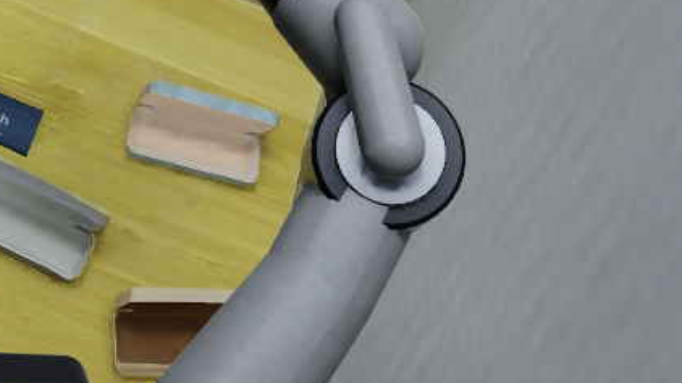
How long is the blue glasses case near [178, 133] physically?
0.16 m
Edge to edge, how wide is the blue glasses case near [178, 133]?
0.10 m
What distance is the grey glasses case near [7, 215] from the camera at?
1.30 m
